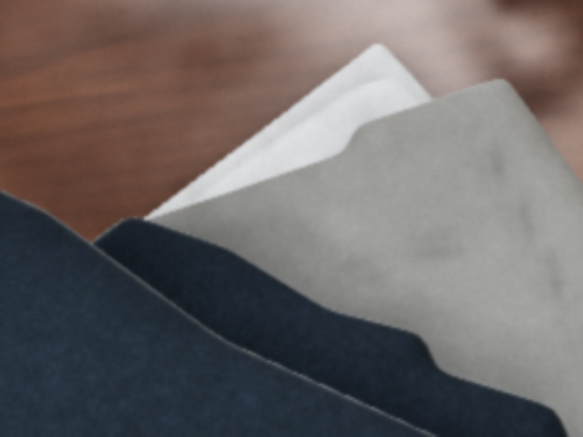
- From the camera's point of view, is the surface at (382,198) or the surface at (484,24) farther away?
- The surface at (484,24).
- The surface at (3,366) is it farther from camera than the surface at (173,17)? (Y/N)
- N.
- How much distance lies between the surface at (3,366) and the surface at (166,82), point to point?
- Approx. 5.1 in.
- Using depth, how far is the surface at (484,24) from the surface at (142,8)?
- Approx. 4.4 in.
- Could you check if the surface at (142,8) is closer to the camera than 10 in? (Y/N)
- N.
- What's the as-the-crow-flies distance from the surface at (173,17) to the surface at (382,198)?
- Approx. 4.4 in.
